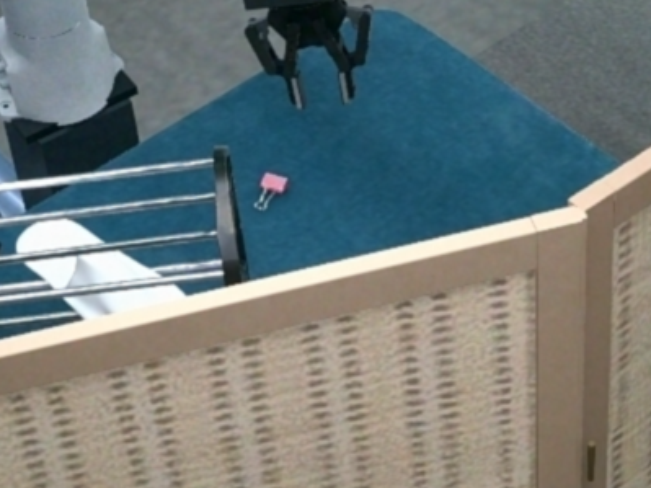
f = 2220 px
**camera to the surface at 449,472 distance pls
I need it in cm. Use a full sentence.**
As far as I can tell, the surface at 449,472 is 158 cm from the camera.

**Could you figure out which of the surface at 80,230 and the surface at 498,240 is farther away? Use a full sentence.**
Seen from the camera, of the surface at 80,230 and the surface at 498,240 the further one is the surface at 80,230.

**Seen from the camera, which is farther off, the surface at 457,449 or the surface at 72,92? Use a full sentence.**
Looking at the surface at 457,449 and the surface at 72,92, the one further back is the surface at 72,92.

